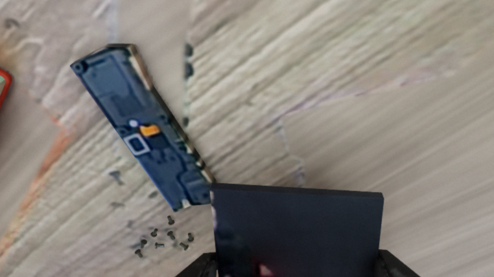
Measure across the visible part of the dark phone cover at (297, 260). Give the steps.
Real size: about 4.3 cm
Edges: (216, 256), (374, 265)
Size in pixels = sqrt((374 - 216)^2 + (265 - 256)^2) = 158 px
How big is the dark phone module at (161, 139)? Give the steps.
Real size: about 6.6 cm
Edges: (97, 49), (208, 204)
Size in pixels = sqrt((208 - 97)^2 + (204 - 49)^2) = 191 px
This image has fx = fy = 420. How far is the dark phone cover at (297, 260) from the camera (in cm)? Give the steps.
Distance = focal length * real size / size in pixels = 420 * 4.3 / 158 = 11.4 cm
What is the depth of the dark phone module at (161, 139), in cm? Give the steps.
Distance = focal length * real size / size in pixels = 420 * 6.6 / 191 = 14.5 cm
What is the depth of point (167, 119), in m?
0.140
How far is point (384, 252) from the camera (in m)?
0.113
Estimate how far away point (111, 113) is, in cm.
13.9
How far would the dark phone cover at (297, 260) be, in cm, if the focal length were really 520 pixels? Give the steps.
Distance = focal length * real size / size in pixels = 520 * 4.3 / 158 = 14.2 cm
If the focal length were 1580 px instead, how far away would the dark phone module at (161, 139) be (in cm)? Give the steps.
Distance = focal length * real size / size in pixels = 1580 * 6.6 / 191 = 54.6 cm
